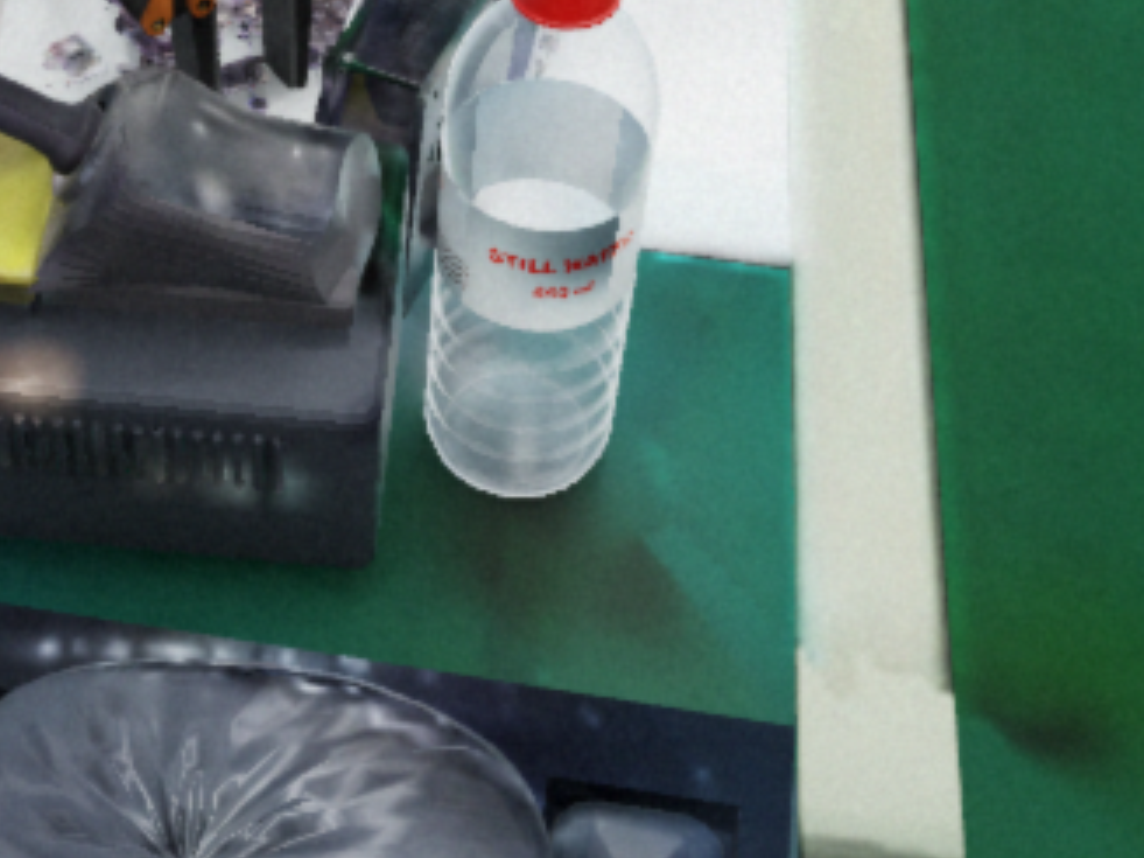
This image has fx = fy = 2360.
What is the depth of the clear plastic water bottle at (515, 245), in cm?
72.0
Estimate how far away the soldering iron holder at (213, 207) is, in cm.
73.9
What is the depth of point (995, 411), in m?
0.83
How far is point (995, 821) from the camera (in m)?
0.72
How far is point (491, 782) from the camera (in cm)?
60.4
